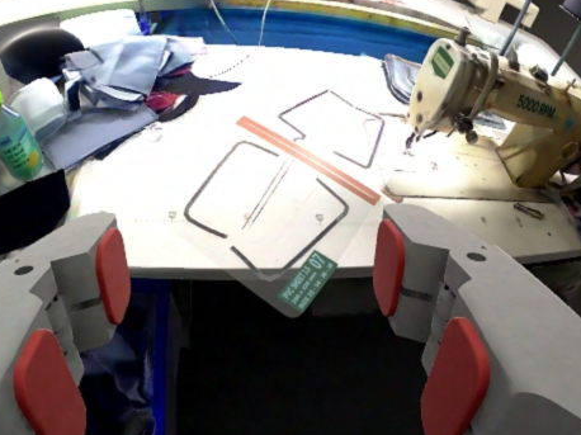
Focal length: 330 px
The estimated distance from the clear sewing template near 275,198 to the spot at 203,299 is 30.0 in.
Comparing how far the spot at 203,299 and the clear sewing template near 275,198 are from the camera, the nearer is the clear sewing template near 275,198.
The distance between the camera and the spot at 155,392 comes out to 16.4 in.
From the look of it, the spot at 149,57 is 21.5 in from the camera.
In camera coordinates, the spot at 365,285 has a depth of 46.4 in.
